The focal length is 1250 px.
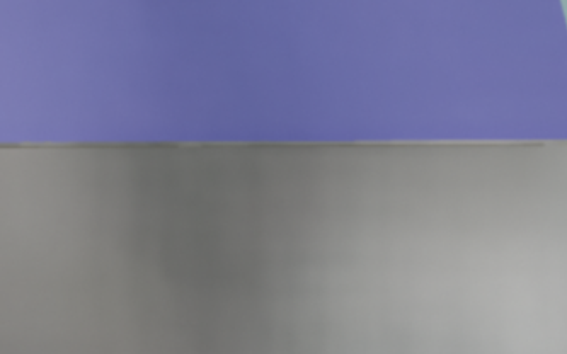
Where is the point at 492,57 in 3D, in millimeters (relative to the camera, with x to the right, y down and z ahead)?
(15, -9, 90)

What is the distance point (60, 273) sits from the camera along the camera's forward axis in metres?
0.09

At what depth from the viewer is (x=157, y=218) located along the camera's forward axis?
0.281 feet

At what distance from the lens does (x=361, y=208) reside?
8.5 cm

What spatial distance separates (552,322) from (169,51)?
3.3 cm

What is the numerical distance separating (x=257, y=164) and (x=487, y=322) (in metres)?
0.02

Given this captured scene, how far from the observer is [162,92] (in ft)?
0.29

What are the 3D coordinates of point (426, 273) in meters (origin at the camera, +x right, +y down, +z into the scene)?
(0.010, 0.007, 0.087)

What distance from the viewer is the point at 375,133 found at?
0.09 meters

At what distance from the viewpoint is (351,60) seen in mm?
90

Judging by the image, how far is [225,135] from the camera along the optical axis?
8.4 centimetres

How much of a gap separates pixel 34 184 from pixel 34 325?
0.40 inches

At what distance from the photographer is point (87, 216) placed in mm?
86

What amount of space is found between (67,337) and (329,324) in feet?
0.06

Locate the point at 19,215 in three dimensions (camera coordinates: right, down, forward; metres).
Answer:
(-0.018, 0.003, 0.085)

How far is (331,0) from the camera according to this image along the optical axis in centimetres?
9.5
